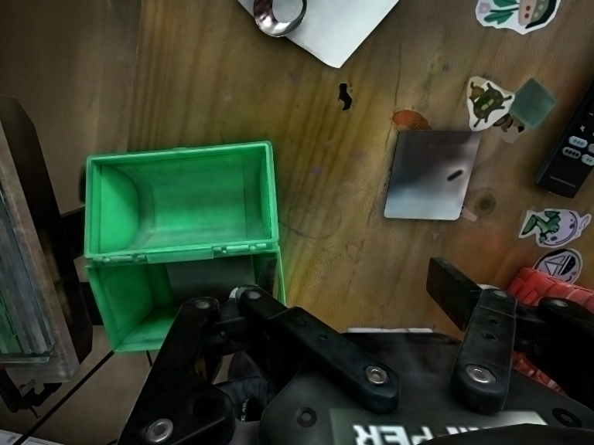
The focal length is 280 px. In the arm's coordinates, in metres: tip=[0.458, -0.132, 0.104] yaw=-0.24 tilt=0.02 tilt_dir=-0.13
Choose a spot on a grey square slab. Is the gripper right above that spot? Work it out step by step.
Grey square slab: at (442, 157)
Spot straight below the gripper: (329, 221)
Error right in the image ≈ 0.093 m
Error up in the image ≈ 0.059 m
Image right, in the arm's axes = (cos(yaw), sin(yaw)) = (cos(-0.24), sin(-0.24)) = (0.971, -0.238)
Image up, in the arm's axes = (-sin(yaw), cos(yaw)) = (0.238, 0.971)
Move = error right · image right + error up · image up = 0.093 · (0.971, -0.238) + 0.059 · (0.238, 0.971) = (0.104, 0.035) m
Goal = tip + move = (0.458, -0.132) + (0.104, 0.035) = (0.562, -0.097) m
Distance to move = √(0.104² + 0.035²) = 0.110 m
Lined up (within 0.02 m)? 0.110 ≥ 0.02, so no
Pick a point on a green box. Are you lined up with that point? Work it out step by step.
Green box: at (223, 217)
Spot straight below the gripper: (329, 221)
Error right in the image ≈ -0.094 m
Error up in the image ≈ 0.008 m
Image right, in the arm's axes = (cos(yaw), sin(yaw)) = (cos(-0.24), sin(-0.24)) = (0.971, -0.238)
Image up, in the arm's axes = (-sin(yaw), cos(yaw)) = (0.238, 0.971)
Move = error right · image right + error up · image up = -0.094 · (0.971, -0.238) + 0.008 · (0.238, 0.971) = (-0.089, 0.030) m
Goal = tip + move = (0.458, -0.132) + (-0.089, 0.030) = (0.369, -0.102) m
Distance to move = √((-0.089)² + 0.030²) = 0.094 m
Lined up (within 0.02 m)? 0.094 ≥ 0.02, so no
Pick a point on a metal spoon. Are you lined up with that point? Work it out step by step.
Metal spoon: at (264, 14)
Spot straight below the gripper: (329, 221)
Error right in the image ≈ -0.054 m
Error up in the image ≈ 0.159 m
Image right, in the arm's axes = (cos(yaw), sin(yaw)) = (cos(-0.24), sin(-0.24)) = (0.971, -0.238)
Image up, in the arm's axes = (-sin(yaw), cos(yaw)) = (0.238, 0.971)
Move = error right · image right + error up · image up = -0.054 · (0.971, -0.238) + 0.159 · (0.238, 0.971) = (-0.015, 0.167) m
Goal = tip + move = (0.458, -0.132) + (-0.015, 0.167) = (0.443, 0.035) m
Distance to move = √((-0.015)² + 0.167²) = 0.168 m
Lined up (within 0.02 m)? 0.168 ≥ 0.02, so no
